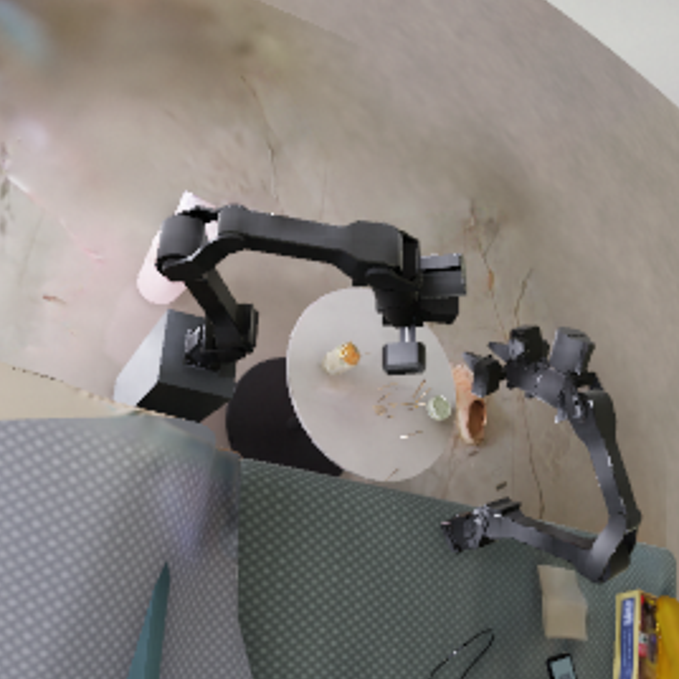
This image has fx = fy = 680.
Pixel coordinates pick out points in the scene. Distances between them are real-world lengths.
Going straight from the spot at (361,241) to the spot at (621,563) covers 654 millimetres.
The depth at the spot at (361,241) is 831 millimetres.
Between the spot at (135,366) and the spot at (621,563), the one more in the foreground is the spot at (621,563).
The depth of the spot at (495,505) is 1200 millimetres.
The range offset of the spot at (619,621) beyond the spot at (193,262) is 682 millimetres.
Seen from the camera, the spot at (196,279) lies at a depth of 864 millimetres.
